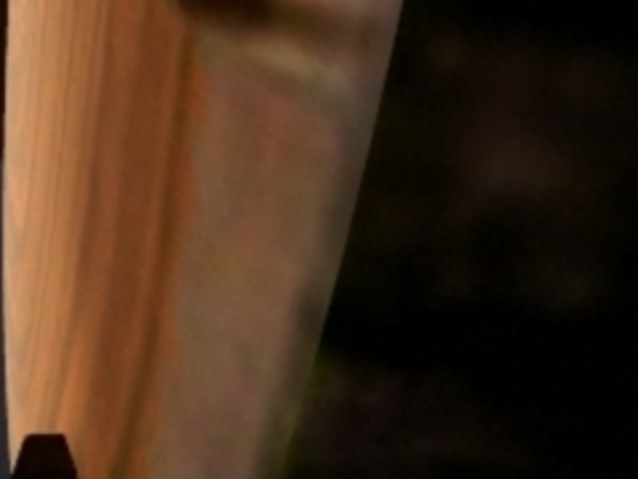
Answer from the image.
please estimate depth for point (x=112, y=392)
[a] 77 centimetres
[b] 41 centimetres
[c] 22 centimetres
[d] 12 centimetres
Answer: d
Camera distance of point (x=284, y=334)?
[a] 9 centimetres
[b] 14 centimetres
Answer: a
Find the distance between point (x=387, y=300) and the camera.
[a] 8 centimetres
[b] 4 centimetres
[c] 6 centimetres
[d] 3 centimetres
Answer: a
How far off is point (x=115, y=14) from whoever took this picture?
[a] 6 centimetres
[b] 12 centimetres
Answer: b
